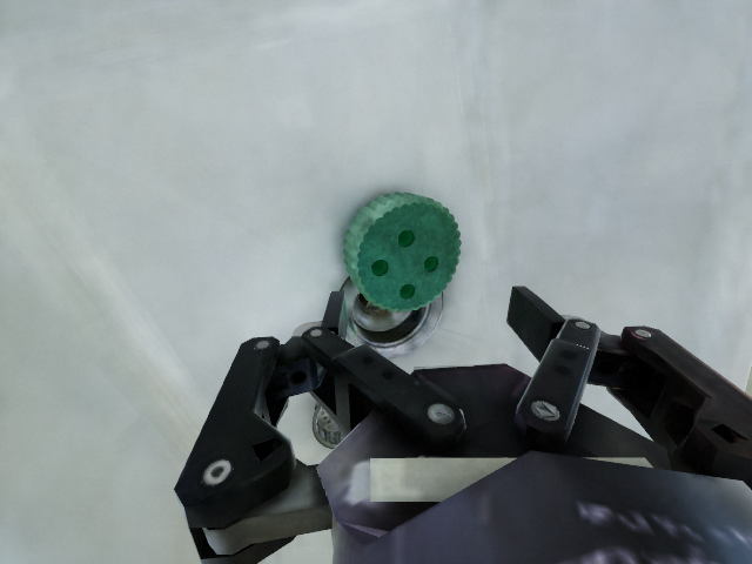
Given the wrist camera frame, should the end effector be moved up or down to point directly at pixel (x=378, y=100)?
(A) down (B) up
(B)
Determine how far the end effector tips are from the green scalloped disc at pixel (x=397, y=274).
(A) 155mm (B) 298mm (C) 81mm
(C)
need to line up on pixel (x=571, y=119), how much each way
(A) left 100mm, up 93mm (B) right 100mm, up 93mm (C) left 100mm, down 93mm (D) right 100mm, down 93mm
(B)
On which side, left or right, of the fingers is pixel (x=112, y=22)?
(A) left (B) right
(A)
Still short of pixel (x=112, y=22) after the jaws advance 80mm straight ahead?
(A) Yes (B) No
(B)
Depth of pixel (x=571, y=119) from the viewer?
(A) 130mm (B) 197mm
(B)
is pixel (x=378, y=100) left of the jaws
(A) Yes (B) No
(A)
